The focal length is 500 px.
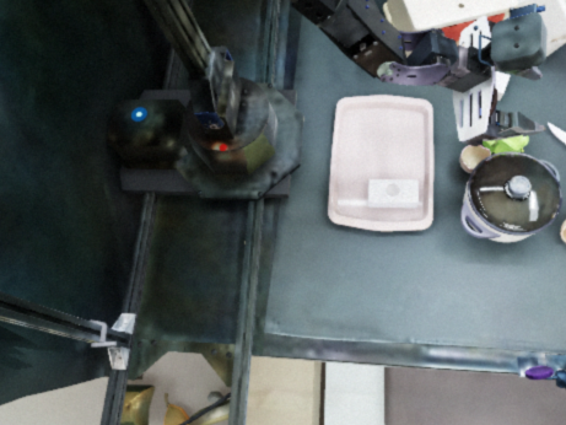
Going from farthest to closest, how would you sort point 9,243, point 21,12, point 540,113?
point 540,113 → point 21,12 → point 9,243

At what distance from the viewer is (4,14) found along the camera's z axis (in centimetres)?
57.5

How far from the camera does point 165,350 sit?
69.2cm

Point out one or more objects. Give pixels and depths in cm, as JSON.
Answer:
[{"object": "lidded pot", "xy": [486, 230], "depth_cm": 65.7}, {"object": "pink tray", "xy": [379, 139], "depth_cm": 77.3}, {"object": "dark pot lid", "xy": [503, 206], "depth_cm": 64.2}]

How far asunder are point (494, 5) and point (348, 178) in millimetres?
322

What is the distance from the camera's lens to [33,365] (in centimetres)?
53.4

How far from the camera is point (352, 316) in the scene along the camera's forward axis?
683 mm

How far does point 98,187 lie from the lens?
654 millimetres

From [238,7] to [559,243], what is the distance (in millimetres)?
661

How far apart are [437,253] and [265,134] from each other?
0.295 meters

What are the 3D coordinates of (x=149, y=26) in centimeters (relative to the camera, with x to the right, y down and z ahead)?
(-21.4, -29.8, 78.5)

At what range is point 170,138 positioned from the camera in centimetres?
73.2

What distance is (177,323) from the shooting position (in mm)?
707

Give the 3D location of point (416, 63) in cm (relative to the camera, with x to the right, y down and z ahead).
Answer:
(15.2, -16.9, 56.1)

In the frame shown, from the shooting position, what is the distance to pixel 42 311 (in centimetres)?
48.2

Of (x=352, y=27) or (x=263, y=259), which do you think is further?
(x=263, y=259)

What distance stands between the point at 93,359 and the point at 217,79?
40.2 cm

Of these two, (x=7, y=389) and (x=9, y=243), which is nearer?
(x=9, y=243)
